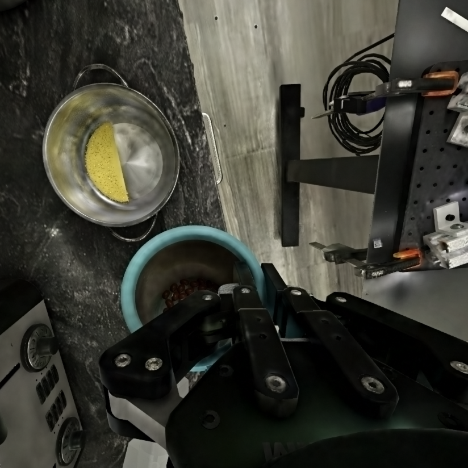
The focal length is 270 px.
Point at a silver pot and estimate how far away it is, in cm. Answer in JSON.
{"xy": [156, 178], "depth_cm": 29.6}
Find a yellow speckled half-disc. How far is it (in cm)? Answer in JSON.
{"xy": [103, 150], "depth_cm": 28.4}
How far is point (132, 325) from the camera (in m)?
0.14
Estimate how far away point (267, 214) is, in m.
1.18
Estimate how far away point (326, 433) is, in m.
0.06
